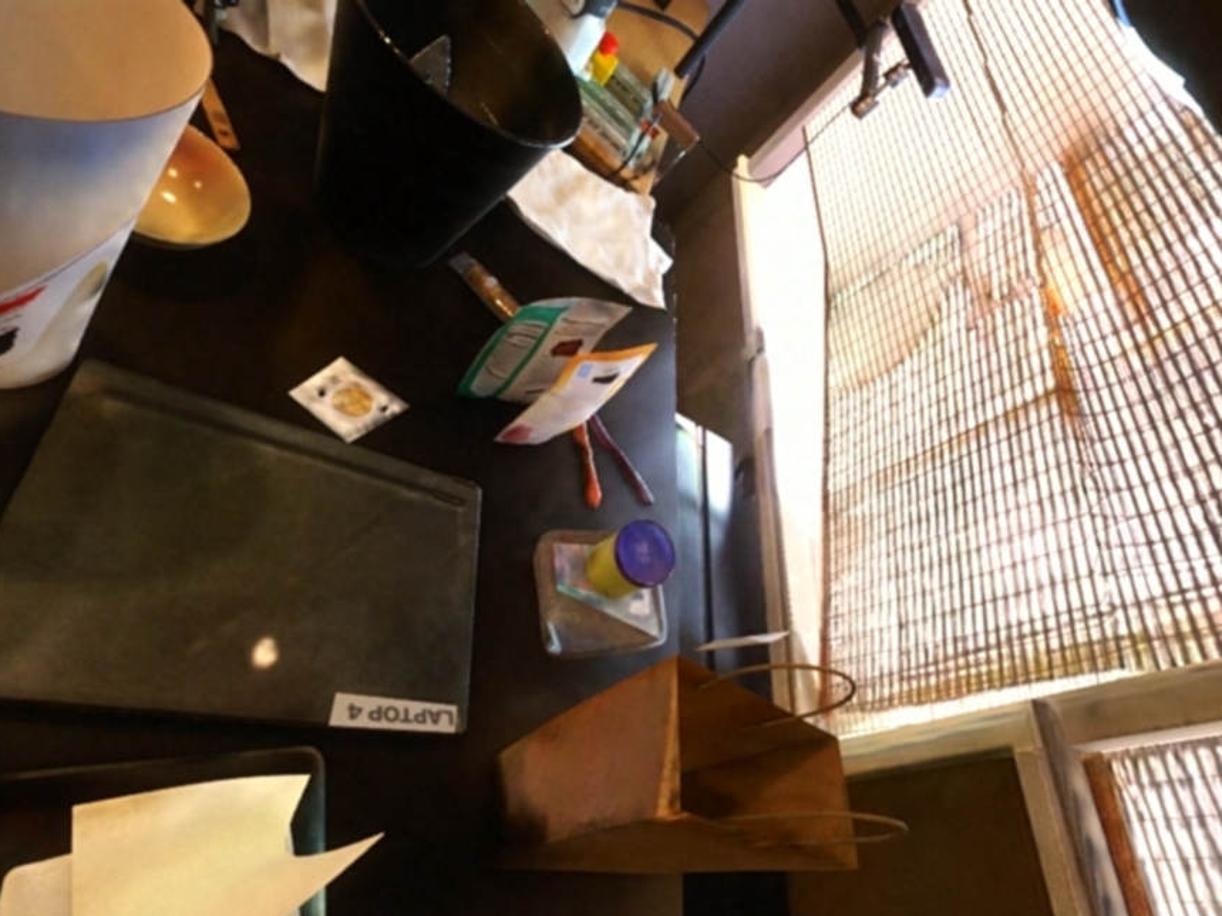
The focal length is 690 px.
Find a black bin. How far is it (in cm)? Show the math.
Location: (373, 134)
Edges: (320, 135), (577, 135)
Apparent span = 577 − 320 = 257 px
Actual span ≈ 28.5 cm
Distance from the camera = focal length × actual span / apparent span = 690 × 28.5 / 257 = 76.5 cm
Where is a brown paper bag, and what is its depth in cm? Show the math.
Location: (763, 777)
Edges: (493, 763), (842, 763)
Apparent span = 842 − 493 = 349 px
Actual span ≈ 34.3 cm
Distance from the camera = focal length × actual span / apparent span = 690 × 34.3 / 349 = 67.8 cm
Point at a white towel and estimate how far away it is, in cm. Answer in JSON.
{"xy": [605, 219], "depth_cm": 120.8}
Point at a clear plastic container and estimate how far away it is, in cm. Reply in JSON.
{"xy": [630, 623], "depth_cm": 82.6}
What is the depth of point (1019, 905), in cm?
102.1
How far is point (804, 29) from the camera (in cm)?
211.8
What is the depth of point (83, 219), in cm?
43.5
